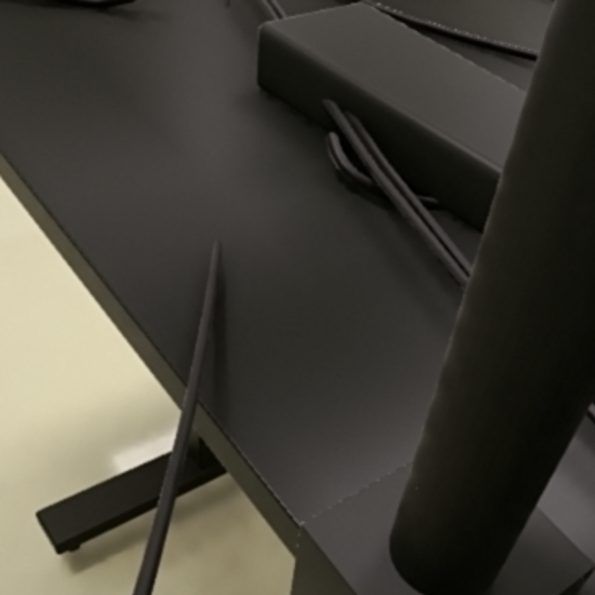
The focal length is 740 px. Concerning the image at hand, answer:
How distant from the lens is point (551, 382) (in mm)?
132

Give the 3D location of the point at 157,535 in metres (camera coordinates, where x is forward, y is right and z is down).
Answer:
(0.168, -0.031, 0.054)

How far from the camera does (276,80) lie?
1.363ft

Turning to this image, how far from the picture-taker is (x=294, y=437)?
0.25 meters

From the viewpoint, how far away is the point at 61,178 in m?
0.35

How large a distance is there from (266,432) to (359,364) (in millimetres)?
48

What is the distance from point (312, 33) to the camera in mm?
408

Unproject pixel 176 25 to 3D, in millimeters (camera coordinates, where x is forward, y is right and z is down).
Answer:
(481, -67, -157)

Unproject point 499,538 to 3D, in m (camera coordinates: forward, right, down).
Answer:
(0.169, 0.049, 0.058)

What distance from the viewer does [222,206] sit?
34.5cm

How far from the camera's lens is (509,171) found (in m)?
0.12

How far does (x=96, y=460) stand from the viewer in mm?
1279

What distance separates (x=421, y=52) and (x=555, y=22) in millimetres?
314

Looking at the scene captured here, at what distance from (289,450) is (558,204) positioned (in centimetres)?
15.2

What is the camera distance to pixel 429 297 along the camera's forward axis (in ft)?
1.02
